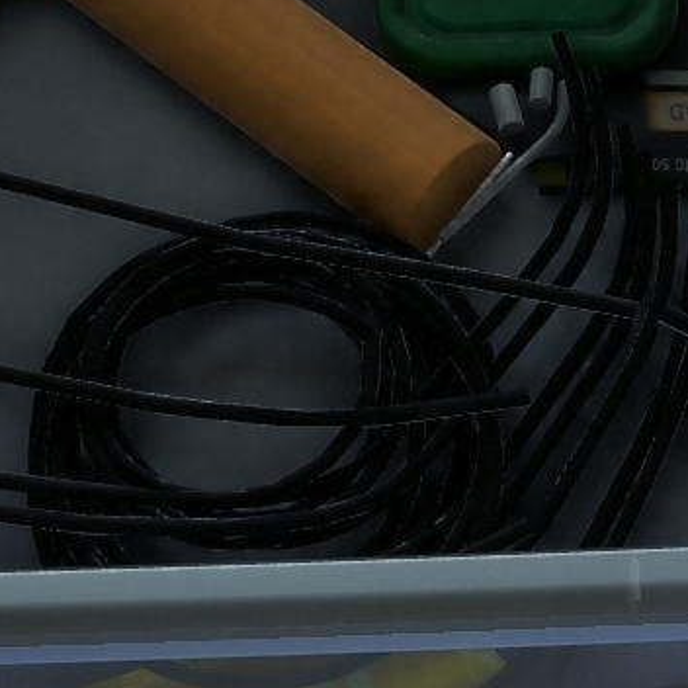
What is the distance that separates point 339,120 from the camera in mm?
1085

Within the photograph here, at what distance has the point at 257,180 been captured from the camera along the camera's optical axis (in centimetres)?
110.8

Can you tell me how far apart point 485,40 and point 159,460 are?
154 millimetres

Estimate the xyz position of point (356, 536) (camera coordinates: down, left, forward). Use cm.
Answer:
(5.0, -0.3, 105.0)

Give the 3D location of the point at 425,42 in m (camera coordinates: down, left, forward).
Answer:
(-0.083, -0.022, 1.111)

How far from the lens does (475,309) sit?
3.558ft

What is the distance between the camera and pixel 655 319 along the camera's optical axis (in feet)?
3.464

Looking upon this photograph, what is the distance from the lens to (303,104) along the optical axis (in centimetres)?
109.0

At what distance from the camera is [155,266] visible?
106.3 cm

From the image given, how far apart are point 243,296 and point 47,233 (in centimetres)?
6.7

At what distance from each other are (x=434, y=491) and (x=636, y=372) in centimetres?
6.1

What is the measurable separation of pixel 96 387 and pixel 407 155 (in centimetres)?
10.9

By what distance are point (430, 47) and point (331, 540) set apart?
0.148 meters

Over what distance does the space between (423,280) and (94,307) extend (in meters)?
0.089

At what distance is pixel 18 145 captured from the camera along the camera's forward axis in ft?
3.666

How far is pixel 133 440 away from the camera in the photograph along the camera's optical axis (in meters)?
1.067

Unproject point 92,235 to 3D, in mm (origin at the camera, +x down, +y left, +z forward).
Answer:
(-30, 68, 1101)

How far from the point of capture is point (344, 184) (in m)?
1.087
